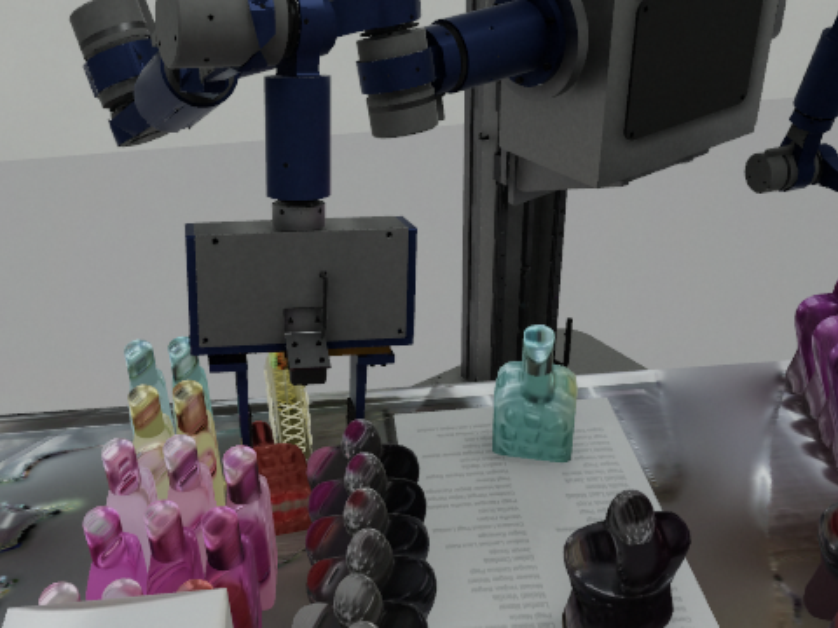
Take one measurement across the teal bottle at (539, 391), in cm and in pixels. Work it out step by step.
Actual size: about 5.8 cm
Opposite edges: (494, 388), (575, 395)
Size in the image = sqrt((575 - 494)^2 + (395 - 388)^2) = 81 px
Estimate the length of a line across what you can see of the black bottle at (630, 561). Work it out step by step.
Actual size: about 7.1 cm
Opposite edges: (563, 560), (682, 563)
Size in the image = sqrt((682 - 563)^2 + (563 - 560)^2) = 119 px
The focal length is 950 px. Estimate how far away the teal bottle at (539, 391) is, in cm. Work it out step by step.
Depth = focal length * actual size / size in the image = 950 * 5.8 / 81 = 68.0 cm
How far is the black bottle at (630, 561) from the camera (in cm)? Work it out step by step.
Depth = focal length * actual size / size in the image = 950 * 7.1 / 119 = 56.7 cm
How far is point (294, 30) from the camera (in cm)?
59.2
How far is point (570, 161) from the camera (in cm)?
116.7
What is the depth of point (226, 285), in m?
0.630
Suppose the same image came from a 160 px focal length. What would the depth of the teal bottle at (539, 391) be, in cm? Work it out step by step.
Depth = focal length * actual size / size in the image = 160 * 5.8 / 81 = 11.5 cm
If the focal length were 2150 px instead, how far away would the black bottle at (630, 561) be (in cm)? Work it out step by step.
Depth = focal length * actual size / size in the image = 2150 * 7.1 / 119 = 128.3 cm
